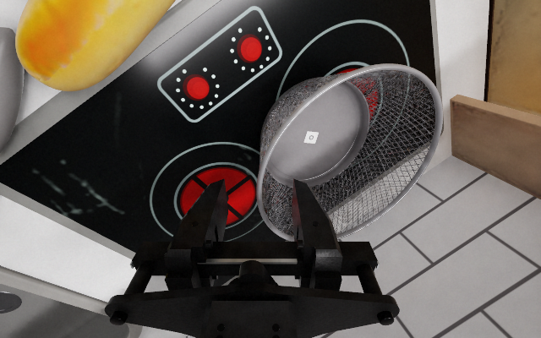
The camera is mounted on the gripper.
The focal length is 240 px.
How far sideways must you move the gripper to be aligned with the grey mesh container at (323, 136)? I need it in centimetres. No need to be exact. Write numbers in words.

Five centimetres to the right.

How far sideways must you move the gripper to be aligned with the surface at (64, 155)? I need it in centimetres. No need to be exact. Write numbers in words.

Eleven centimetres to the left.

How far sideways must you move the gripper to be aligned with the surface at (12, 323)? I need it in centimetres. No need to be exact. Write numbers in words.

Twenty-seven centimetres to the left.

How far sideways must you move the gripper to be aligned with the surface at (207, 65)? I need it in centimetres. No need to be exact. Write numbers in words.

Three centimetres to the left.

how far do the fingers have to go forward to get to the grey mesh container
I need it in centimetres. No need to be exact. Write numbers in words.

Six centimetres.

Compute the distance along the gripper's forward axis from the finger tips to the surface at (207, 65). I need it in centimetres. No need to be exact. Write numbers in words.

Four centimetres.

How far off is the surface at (12, 323) from whoever took this picture? I need it in centimetres. No need to be exact. Write numbers in words.

Twenty-five centimetres.

